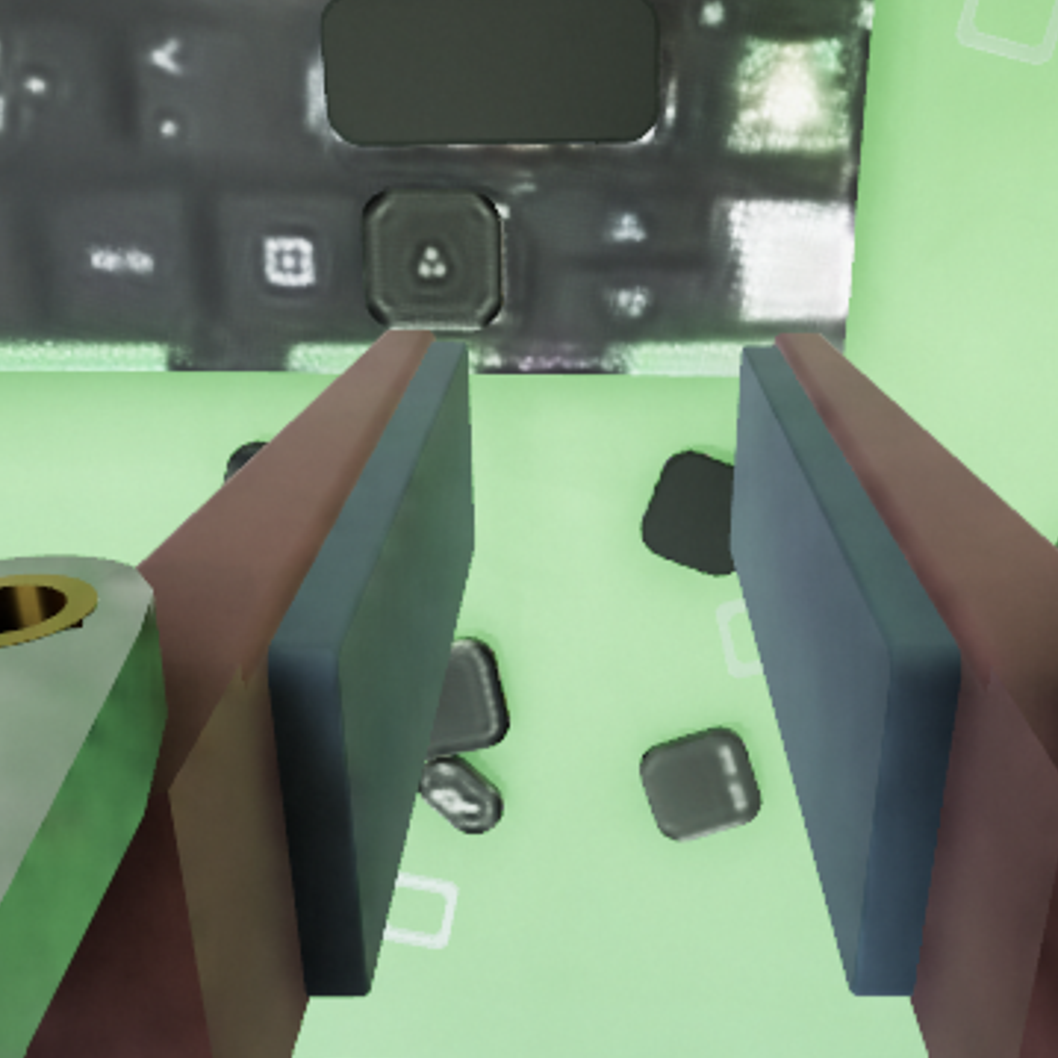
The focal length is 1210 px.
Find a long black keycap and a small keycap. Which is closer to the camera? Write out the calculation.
Long black keycap: pixel (517, 45), depth ~ 14.2 cm
Small keycap: pixel (688, 788), depth ~ 17.4 cm
Compare the depths: 14.2 < 17.4
Closer to the camera: long black keycap
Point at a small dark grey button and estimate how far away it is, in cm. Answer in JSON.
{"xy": [452, 803], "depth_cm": 17.4}
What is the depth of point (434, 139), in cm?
14.4
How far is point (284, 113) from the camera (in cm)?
14.5
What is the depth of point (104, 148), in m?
0.146
